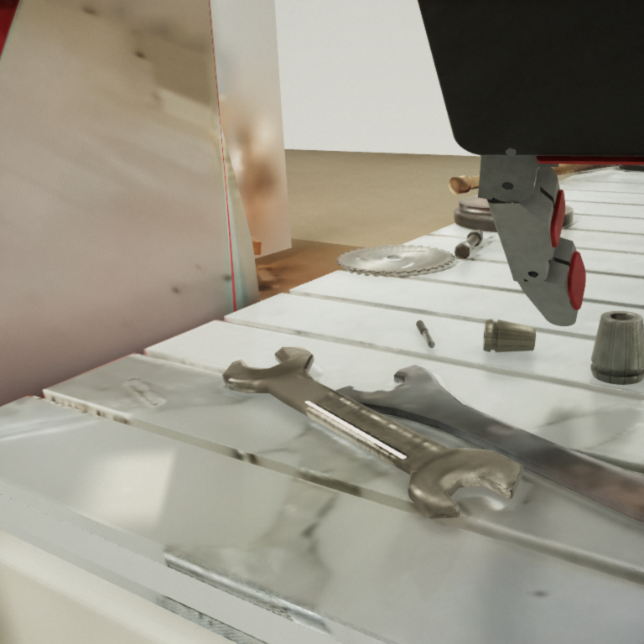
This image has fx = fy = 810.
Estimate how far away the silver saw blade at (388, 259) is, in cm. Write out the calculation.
Actual span: about 11.7 cm
Opposite edges: (336, 259), (454, 259)
Apparent span = 454 - 336 = 118 px
Depth = focal length * actual span / apparent span = 810 * 11.7 / 118 = 80.3 cm
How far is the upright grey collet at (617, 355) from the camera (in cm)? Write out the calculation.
Actual span: about 4.6 cm
Opposite edges: (617, 311), (617, 384)
Apparent span = 384 - 311 = 73 px
Depth = focal length * actual span / apparent span = 810 * 4.6 / 73 = 51.0 cm
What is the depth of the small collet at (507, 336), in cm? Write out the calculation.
Actual span: about 3.5 cm
Opposite edges: (483, 334), (535, 340)
Apparent span = sqrt((535 - 483)^2 + (340 - 334)^2) = 52 px
Depth = focal length * actual span / apparent span = 810 * 3.5 / 52 = 54.5 cm
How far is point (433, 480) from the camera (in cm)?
37.9
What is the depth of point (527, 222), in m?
0.437
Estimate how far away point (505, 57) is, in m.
0.346
